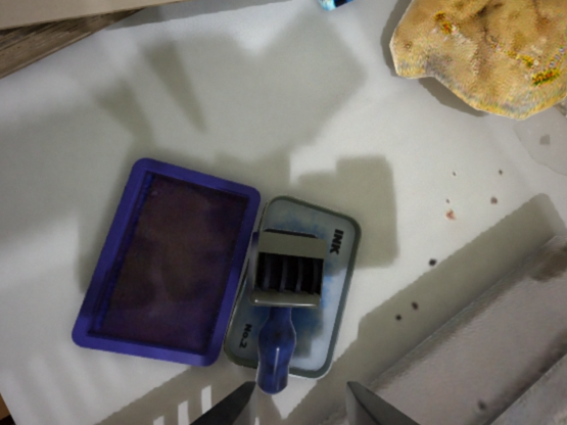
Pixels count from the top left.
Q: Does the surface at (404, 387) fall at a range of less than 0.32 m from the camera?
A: Yes
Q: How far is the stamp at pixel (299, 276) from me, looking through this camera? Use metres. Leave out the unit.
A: 0.139
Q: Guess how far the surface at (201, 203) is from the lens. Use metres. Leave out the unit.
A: 0.161
